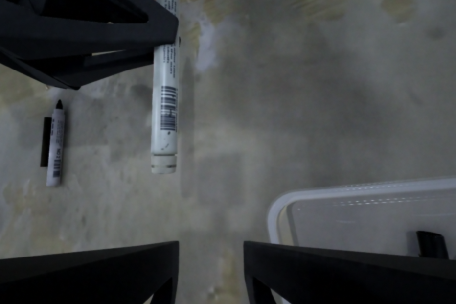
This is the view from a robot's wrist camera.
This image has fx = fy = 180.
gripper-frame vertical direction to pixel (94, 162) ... Up.
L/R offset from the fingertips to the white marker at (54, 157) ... 212 mm left.
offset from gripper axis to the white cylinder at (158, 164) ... 27 mm left, 39 mm up.
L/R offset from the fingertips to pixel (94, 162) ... 150 mm left.
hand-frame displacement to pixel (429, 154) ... 155 mm right, 44 mm up, 45 mm forward.
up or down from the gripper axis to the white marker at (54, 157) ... Up.
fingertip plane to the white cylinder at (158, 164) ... 12 mm.
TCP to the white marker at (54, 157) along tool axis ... 169 mm.
